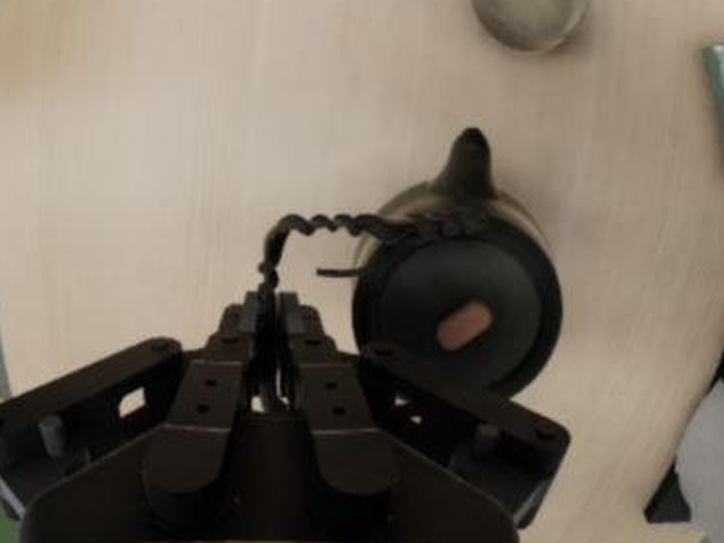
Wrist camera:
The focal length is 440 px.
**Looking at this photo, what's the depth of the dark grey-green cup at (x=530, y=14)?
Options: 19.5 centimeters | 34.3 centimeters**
19.5 centimeters

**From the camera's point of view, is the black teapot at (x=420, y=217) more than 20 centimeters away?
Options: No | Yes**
No

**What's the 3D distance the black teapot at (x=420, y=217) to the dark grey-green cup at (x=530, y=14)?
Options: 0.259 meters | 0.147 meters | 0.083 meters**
0.147 meters

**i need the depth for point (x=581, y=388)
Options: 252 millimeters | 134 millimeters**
252 millimeters

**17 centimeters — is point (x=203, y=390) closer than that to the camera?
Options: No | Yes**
Yes

